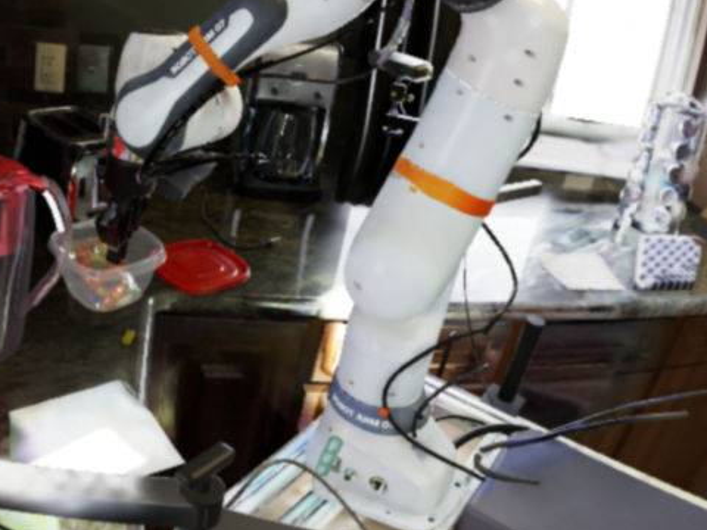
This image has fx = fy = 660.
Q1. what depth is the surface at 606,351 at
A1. 1.39 m

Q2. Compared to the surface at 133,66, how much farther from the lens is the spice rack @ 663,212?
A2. 0.87 m

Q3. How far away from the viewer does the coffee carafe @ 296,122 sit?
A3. 1.38 m

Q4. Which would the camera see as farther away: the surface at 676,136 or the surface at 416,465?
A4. the surface at 676,136

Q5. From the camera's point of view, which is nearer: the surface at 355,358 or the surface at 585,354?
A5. the surface at 355,358

